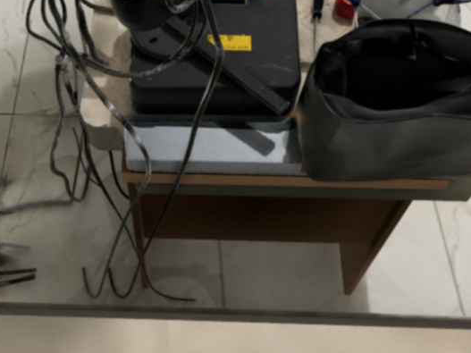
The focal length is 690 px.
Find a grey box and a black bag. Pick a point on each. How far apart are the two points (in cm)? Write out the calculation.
Grey box: at (280, 153), depth: about 118.0 cm
Black bag: at (412, 79), depth: about 114.4 cm
Offset across the image: about 24.6 cm
Depth offset = 118.0 - 114.4 = 3.6 cm
Total distance = sqrt(offset across the image^2 + depth offset^2) = sqrt(24.6^2 + 3.6^2) = 24.9 cm
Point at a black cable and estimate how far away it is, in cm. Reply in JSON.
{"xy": [218, 65], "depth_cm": 96.3}
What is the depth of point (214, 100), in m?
1.217
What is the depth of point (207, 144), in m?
1.194
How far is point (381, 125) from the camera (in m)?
1.024
